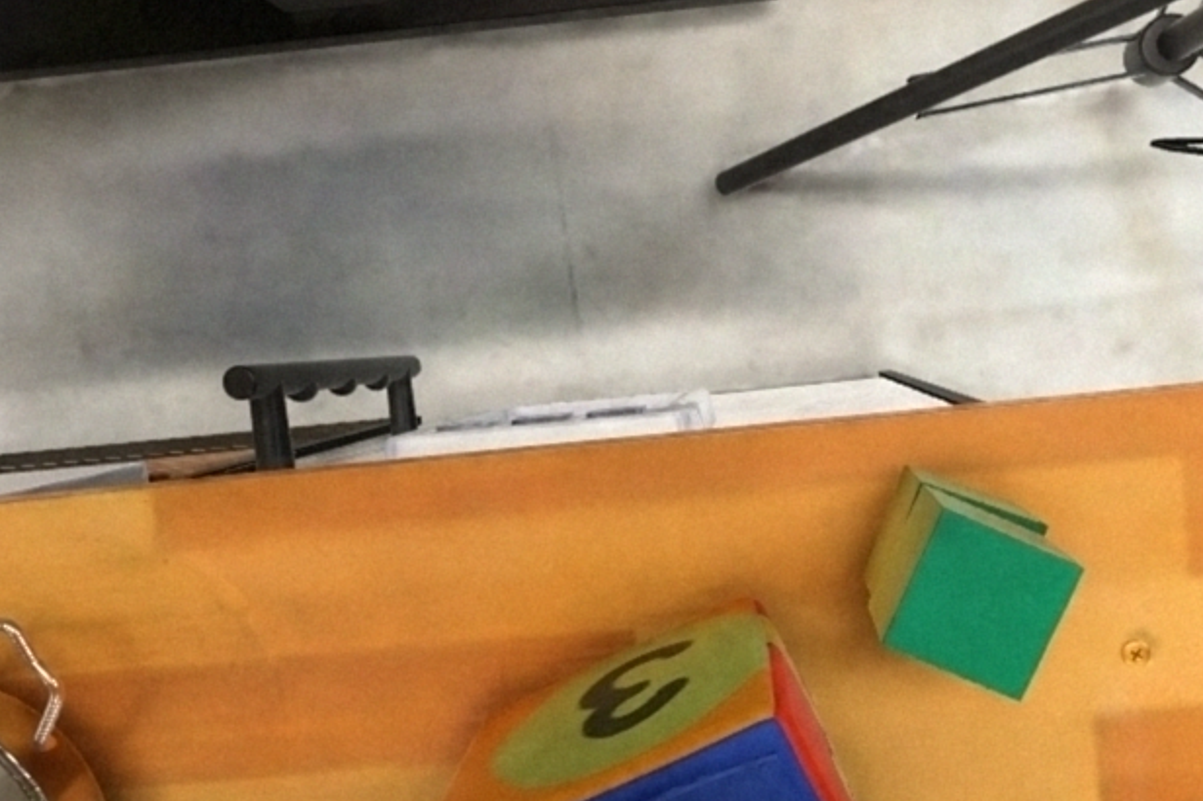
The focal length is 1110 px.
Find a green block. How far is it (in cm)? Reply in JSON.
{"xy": [946, 567], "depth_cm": 21.2}
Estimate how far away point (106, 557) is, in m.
0.282
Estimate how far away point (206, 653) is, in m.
0.283
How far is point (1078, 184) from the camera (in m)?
0.815
